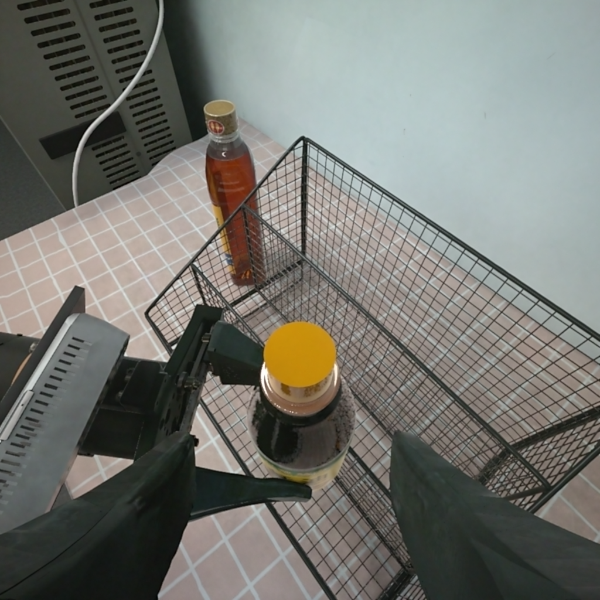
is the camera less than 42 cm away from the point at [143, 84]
No.
